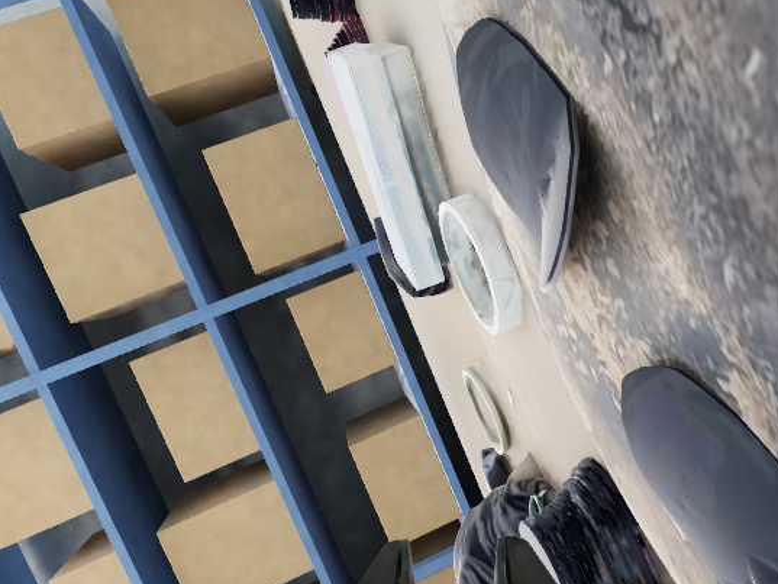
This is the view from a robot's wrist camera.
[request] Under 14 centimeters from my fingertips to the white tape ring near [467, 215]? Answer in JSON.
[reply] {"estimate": false}
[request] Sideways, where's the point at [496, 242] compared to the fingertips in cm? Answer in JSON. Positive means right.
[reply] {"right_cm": 3.0}
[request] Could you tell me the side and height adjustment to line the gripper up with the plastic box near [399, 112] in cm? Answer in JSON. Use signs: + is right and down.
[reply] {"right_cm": -2.8, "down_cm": -2.3}
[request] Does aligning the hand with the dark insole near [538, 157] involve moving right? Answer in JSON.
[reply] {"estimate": true}
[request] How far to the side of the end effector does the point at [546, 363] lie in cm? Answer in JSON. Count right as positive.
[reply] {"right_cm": 6.1}
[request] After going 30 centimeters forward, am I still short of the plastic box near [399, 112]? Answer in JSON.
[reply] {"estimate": true}
